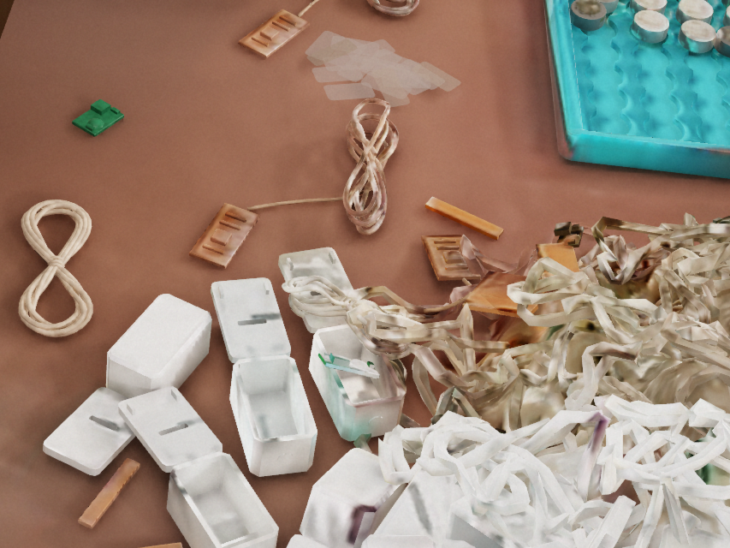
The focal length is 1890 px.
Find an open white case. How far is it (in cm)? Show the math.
Location: (246, 310)
Endpoints: (231, 385), (296, 366)
Span in pixels = √((296 − 231)² + (385 − 366)²) = 68 px
Real span ≈ 1.6 cm
Depth = focal length × real span ÷ span in pixels = 1890 × 1.6 ÷ 68 = 44.5 cm
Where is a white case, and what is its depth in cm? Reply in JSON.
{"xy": [147, 363], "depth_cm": 44.5}
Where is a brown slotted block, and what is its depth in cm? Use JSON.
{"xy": [441, 259], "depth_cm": 49.6}
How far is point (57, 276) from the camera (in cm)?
47.9
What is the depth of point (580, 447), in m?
0.41
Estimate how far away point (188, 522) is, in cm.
41.7
